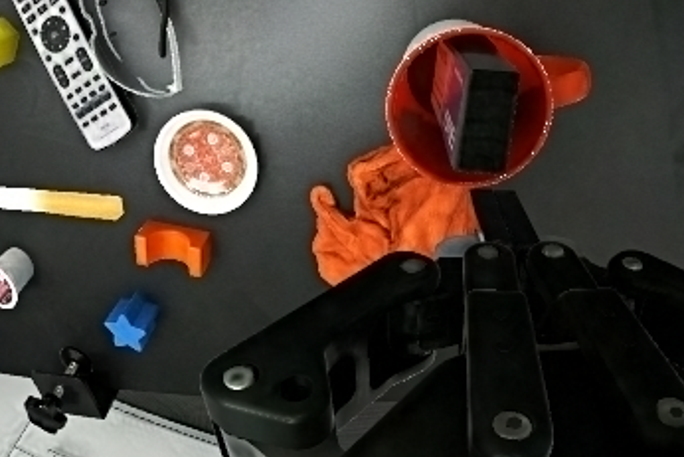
The gripper must shift which way to line up with the remote control at column 56, row 12, left or right?
Left.
On which side, left or right, of the fingers is the clear safety glasses at column 91, row 4?
Left.
Should the end effector go left or right so it's aligned with point column 303, row 14?
Left.
How deep is the remote control at column 56, row 12 relative to the fingertips, in the gripper's pointing direction?
22.0 centimetres.
How far is the clear safety glasses at column 91, row 4 displaced vertically from the end effector's aim, in the end effector frame?
Up 6.9 centimetres.
